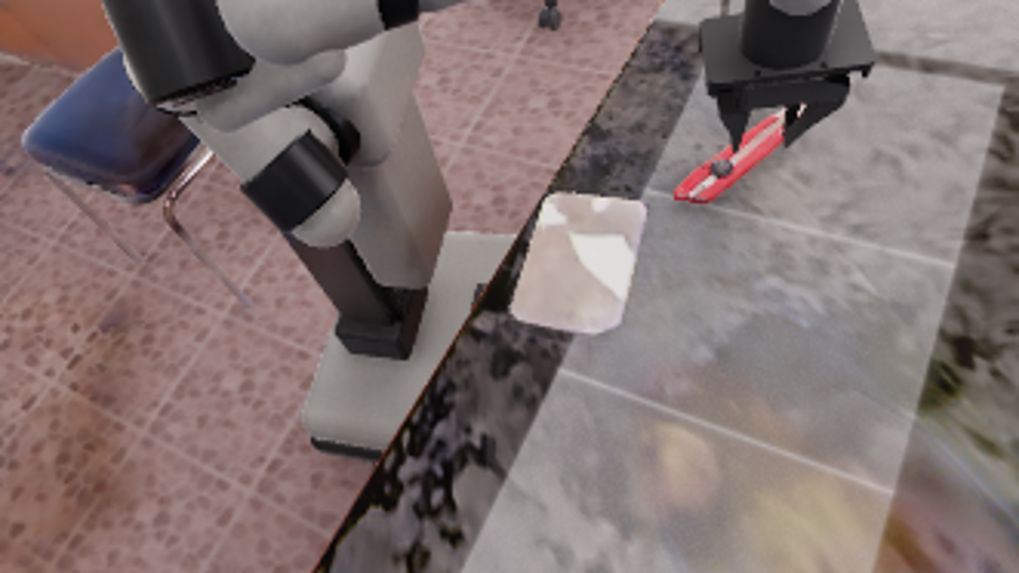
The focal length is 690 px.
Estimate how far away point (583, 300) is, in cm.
63.3
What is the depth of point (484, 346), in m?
0.636
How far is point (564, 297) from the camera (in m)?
0.639
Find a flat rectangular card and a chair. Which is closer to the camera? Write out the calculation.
Flat rectangular card: at (595, 241), depth ≈ 66.0 cm
Chair: at (109, 124), depth ≈ 139.0 cm
Compare the depths: 66.0 < 139.0
Answer: flat rectangular card
